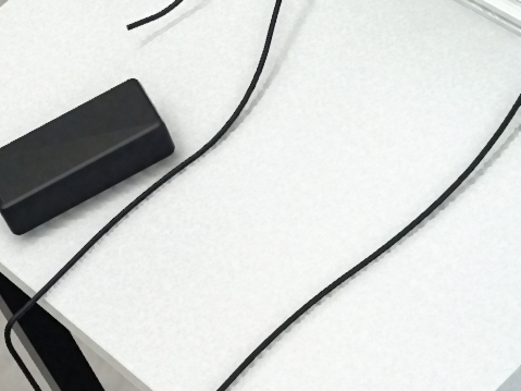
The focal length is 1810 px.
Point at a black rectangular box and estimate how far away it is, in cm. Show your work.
Pixel: (67, 147)
Edge pixels: (55, 117), (96, 194)
Span in pixels = √((96 − 55)² + (194 − 117)²) = 87 px
True span ≈ 6.3 cm
Depth = focal length × true span / span in pixels = 1810 × 6.3 / 87 = 131.1 cm
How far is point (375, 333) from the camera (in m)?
1.136
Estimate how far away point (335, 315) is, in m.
1.153
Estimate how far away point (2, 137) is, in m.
1.330
